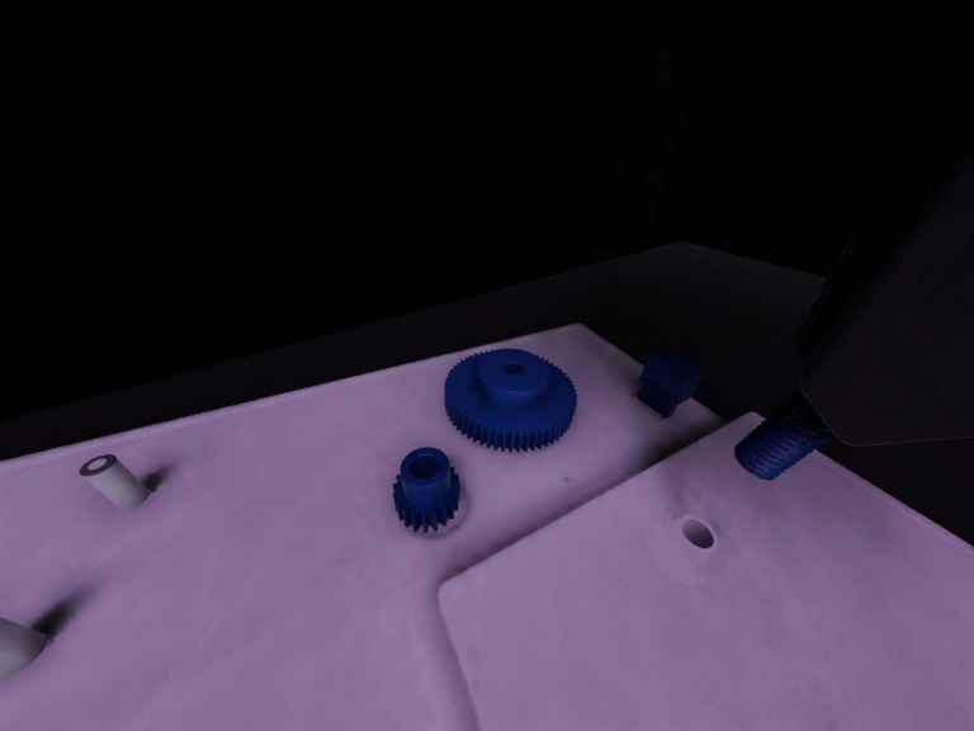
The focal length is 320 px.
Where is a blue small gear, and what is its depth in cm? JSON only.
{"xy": [435, 489], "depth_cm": 9.6}
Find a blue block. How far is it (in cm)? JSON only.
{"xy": [663, 383], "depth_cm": 14.8}
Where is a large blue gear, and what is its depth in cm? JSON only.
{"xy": [497, 399], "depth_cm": 13.5}
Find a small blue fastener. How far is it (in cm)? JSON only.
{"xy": [795, 435], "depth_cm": 5.4}
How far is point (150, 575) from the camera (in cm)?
8.9
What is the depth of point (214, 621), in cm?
8.2
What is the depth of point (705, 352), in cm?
21.8
